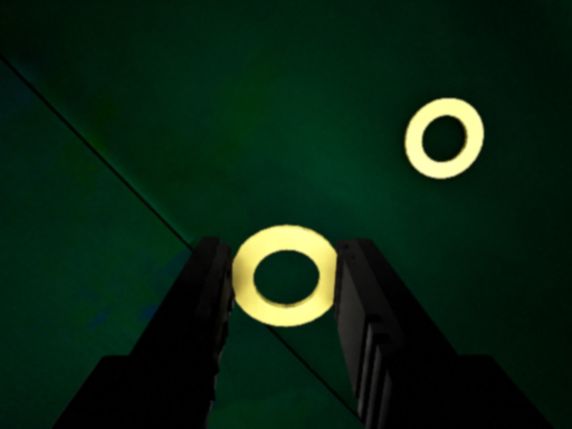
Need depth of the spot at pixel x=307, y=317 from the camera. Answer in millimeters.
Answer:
Roughly 76 mm.
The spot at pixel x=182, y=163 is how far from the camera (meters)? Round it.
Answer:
Roughly 0.11 m.
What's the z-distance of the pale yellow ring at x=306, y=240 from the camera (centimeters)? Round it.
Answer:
Roughly 7 cm.
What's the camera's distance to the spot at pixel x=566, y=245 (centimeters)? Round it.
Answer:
Roughly 12 cm.
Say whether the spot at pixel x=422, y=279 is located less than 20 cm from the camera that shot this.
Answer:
Yes.
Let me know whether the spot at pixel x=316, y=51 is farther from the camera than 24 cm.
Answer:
No.
